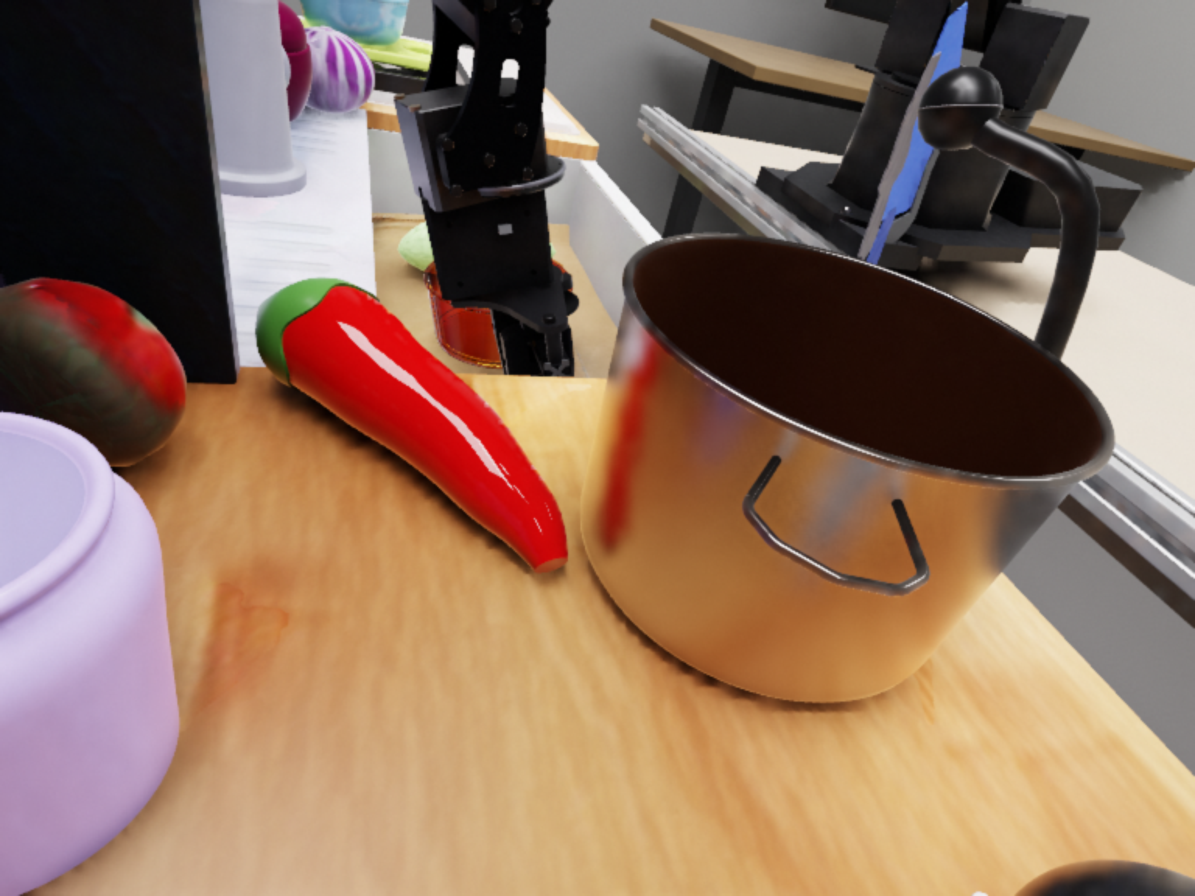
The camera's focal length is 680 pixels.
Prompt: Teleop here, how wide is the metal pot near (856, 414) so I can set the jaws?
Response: 3.2 in

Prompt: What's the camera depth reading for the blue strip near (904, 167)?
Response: 14.3 in

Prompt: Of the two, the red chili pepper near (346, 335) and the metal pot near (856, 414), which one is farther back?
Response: the metal pot

